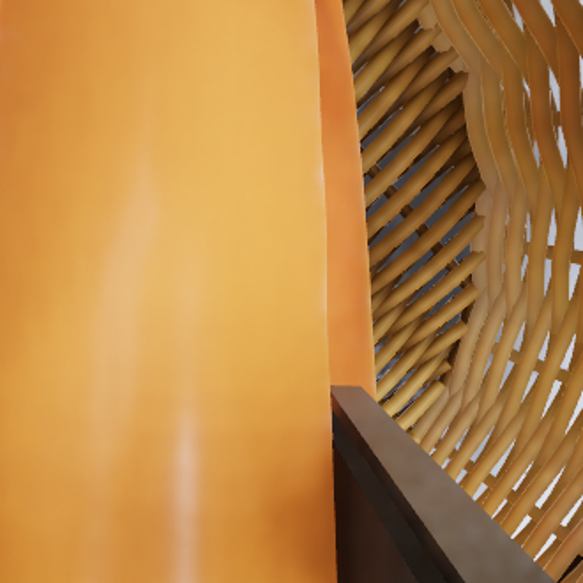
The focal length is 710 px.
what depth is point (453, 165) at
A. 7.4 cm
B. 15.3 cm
B
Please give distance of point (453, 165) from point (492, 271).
2.3 cm
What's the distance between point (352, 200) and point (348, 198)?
0.1 cm
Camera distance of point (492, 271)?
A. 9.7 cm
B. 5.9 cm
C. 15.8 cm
C
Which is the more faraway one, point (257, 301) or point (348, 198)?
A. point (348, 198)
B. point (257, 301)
A
